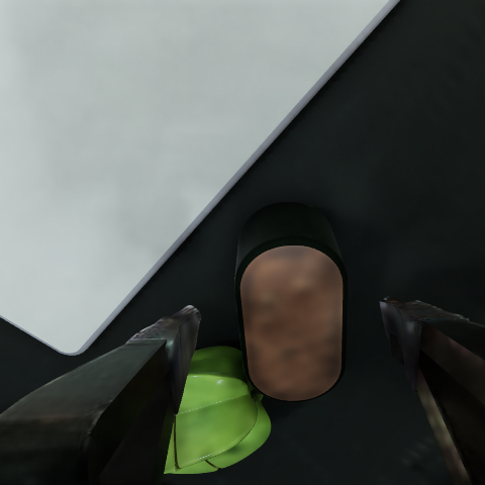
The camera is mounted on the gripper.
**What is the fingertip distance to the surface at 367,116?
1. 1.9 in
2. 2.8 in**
2

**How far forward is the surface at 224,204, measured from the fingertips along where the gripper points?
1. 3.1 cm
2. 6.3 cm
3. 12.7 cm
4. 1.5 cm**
1

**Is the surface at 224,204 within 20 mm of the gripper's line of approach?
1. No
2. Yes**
1

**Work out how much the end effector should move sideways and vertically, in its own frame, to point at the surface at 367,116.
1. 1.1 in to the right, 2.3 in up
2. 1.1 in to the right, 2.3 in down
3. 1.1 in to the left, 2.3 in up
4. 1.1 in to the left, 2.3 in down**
1

